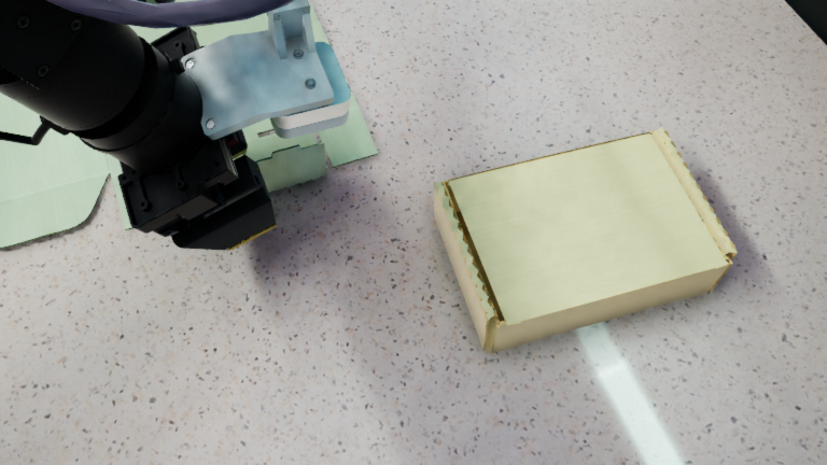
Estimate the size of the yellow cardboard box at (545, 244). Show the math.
Real span ≈ 16.1 cm
Edge pixels: (454, 270), (707, 199)
Span in pixels = √((707 - 454)² + (270 - 199)²) = 263 px
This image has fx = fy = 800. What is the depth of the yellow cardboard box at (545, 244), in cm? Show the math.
Distance = focal length · real span / span in pixels = 800 · 16.1 / 263 = 49.0 cm
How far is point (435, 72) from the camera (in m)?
0.597
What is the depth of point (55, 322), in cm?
47.9
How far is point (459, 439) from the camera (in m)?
0.446
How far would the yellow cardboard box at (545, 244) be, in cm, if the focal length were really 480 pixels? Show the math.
Distance = focal length · real span / span in pixels = 480 · 16.1 / 263 = 29.4 cm
